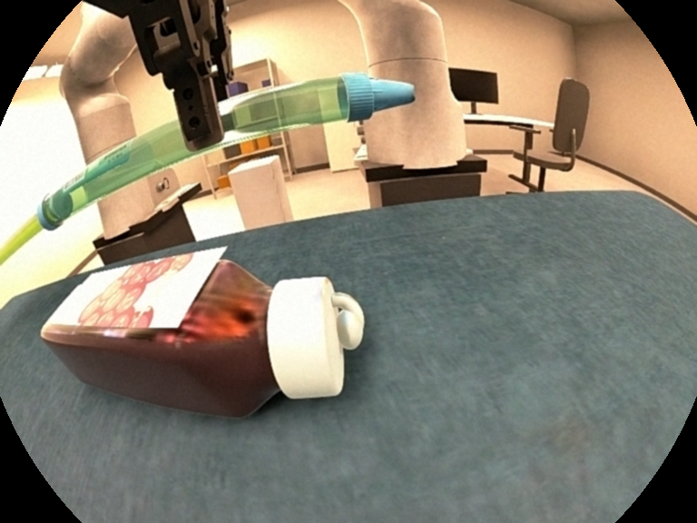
(1) In this image, is the dark brown juice bottle located at 151,312 over 10 cm away from the camera?
Solution: nope
(2) What's the z-distance of the surface at 422,360 from the camera, in cm?
Solution: about 9.3 cm
(3) How far is the dark brown juice bottle located at 151,312 to the surface at 453,441, in cm?
Solution: about 10.5 cm
(4) What distance separates the surface at 453,441 from the camera, in cm?
Solution: about 6.3 cm
